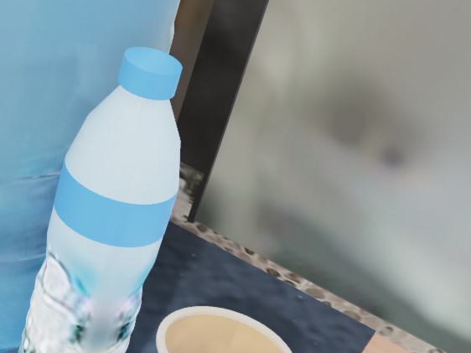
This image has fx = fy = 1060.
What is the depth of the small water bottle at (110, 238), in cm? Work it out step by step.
Actual span ≈ 6.1 cm
Edge pixels: (50, 220), (157, 253)
Span in the image = sqrt((157 - 50)^2 + (253 - 220)^2) = 112 px
Distance = focal length * actual span / span in the image = 1060 * 6.1 / 112 = 57.7 cm
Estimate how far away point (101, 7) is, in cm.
52.9
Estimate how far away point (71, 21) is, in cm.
52.4
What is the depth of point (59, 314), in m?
0.587
